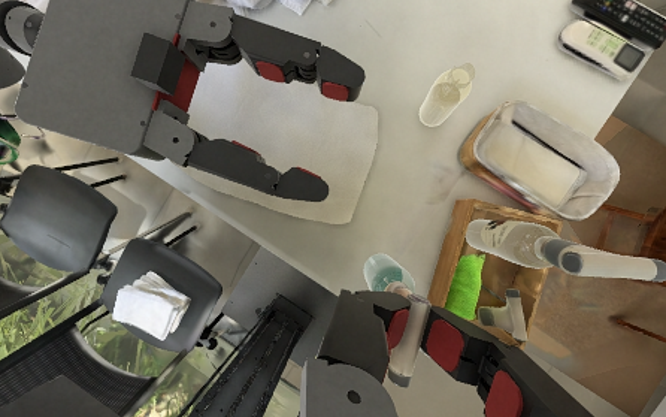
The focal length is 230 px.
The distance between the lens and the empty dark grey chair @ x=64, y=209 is one hundred eight centimetres.
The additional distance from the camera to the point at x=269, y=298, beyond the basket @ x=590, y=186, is sixty-one centimetres.
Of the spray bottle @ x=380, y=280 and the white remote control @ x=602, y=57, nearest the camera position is the spray bottle.
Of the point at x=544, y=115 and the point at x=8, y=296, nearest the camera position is the point at x=544, y=115.
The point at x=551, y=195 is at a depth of forty centimetres.
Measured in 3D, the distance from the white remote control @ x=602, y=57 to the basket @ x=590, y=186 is twenty-four centimetres.
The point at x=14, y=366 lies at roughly eighty-four centimetres from the camera.
